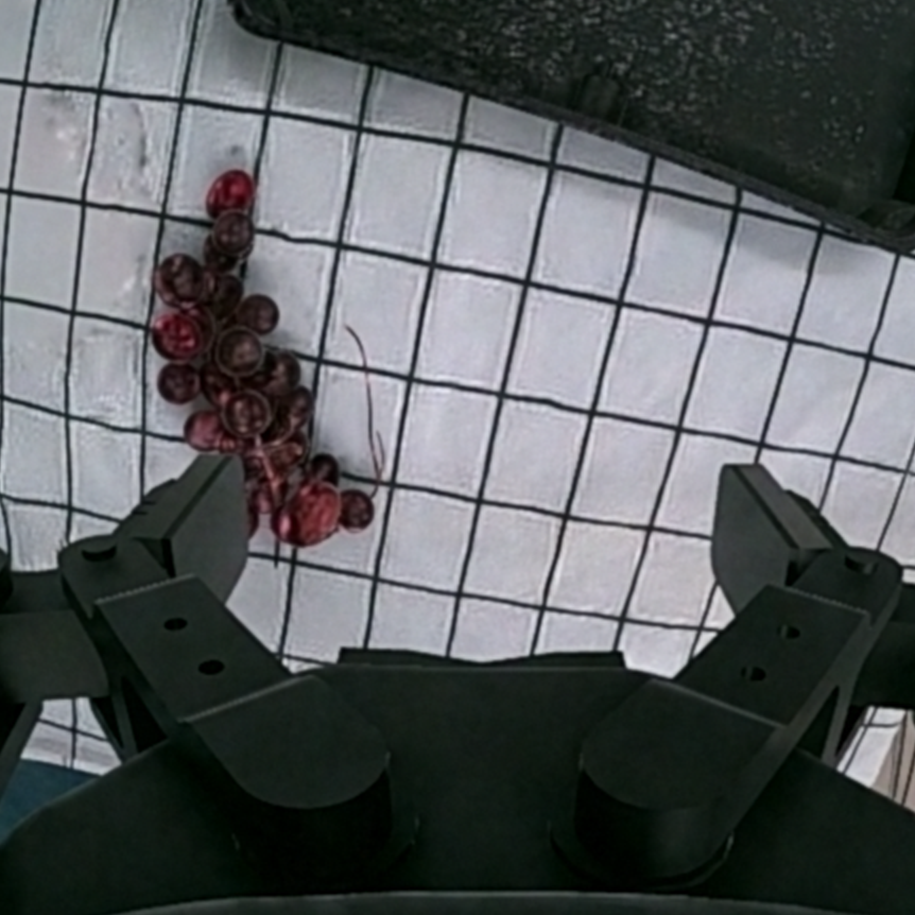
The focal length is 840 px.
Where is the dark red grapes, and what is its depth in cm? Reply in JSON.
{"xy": [252, 439], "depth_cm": 31.3}
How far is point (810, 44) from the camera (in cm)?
30.6
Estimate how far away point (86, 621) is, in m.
0.09
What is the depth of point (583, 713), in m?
0.08
